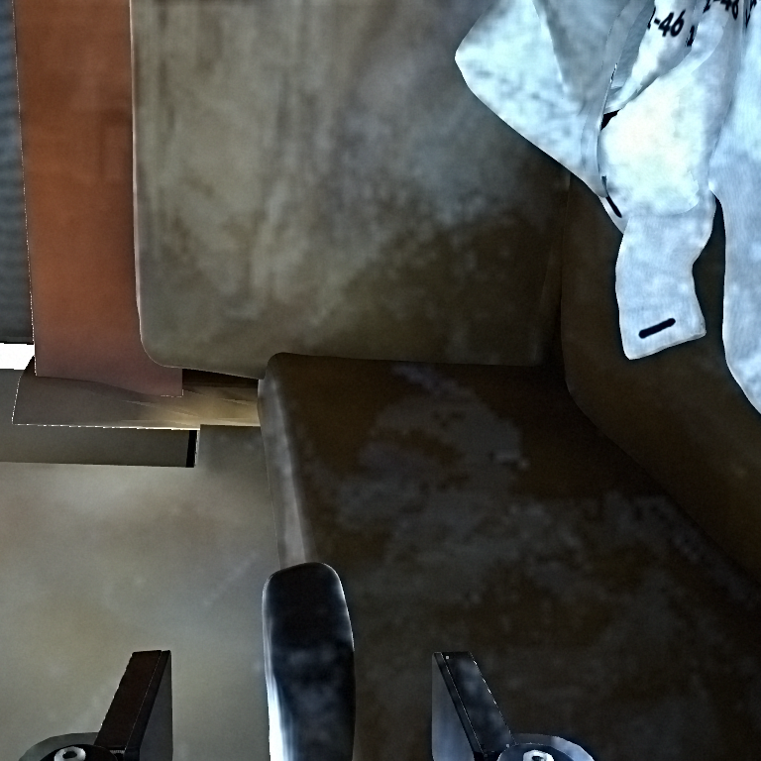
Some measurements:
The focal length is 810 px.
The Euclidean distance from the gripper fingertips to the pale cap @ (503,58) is 40.6 centimetres.
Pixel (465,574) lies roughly 33.5 centimetres from the fingertips.
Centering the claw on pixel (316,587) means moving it 0.4 centimetres to the right and 1.4 centimetres up.
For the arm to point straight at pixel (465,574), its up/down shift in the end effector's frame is 8.1 centimetres down.
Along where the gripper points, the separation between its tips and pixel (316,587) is 2.4 centimetres.
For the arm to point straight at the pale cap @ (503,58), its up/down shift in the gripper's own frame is 21.5 centimetres up.
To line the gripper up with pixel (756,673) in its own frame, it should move 22.7 centimetres to the right and 10.2 centimetres down.
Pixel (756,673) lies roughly 33.5 centimetres from the fingertips.
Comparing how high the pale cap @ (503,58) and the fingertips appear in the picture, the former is higher.
